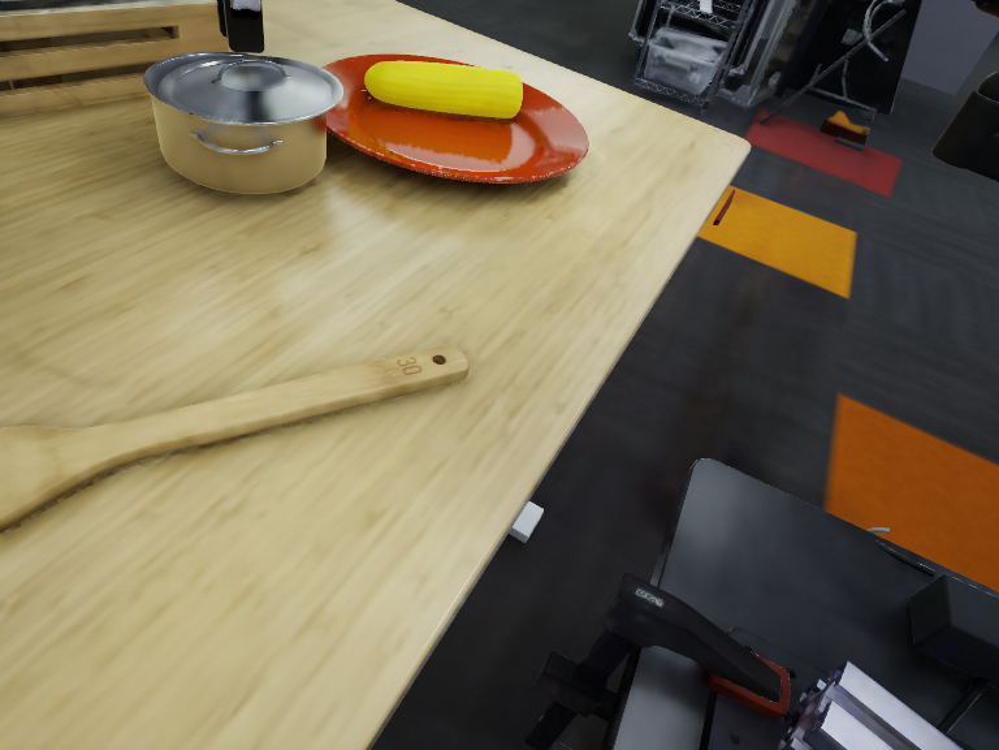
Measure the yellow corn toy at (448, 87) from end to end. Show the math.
Real size ≈ 14.8 cm
Edge pixels: (364, 78), (522, 96)
Apparent size = √((522 - 364)² + (96 - 78)²) = 159 px
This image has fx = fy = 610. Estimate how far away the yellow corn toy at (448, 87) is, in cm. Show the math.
Depth = focal length × real size / apparent size = 610 × 14.8 / 159 = 56.8 cm
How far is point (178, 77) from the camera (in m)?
0.434
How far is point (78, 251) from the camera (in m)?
0.360
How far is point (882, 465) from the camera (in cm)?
160.1
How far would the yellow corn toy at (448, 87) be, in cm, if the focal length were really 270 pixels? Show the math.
Depth = focal length × real size / apparent size = 270 × 14.8 / 159 = 25.1 cm
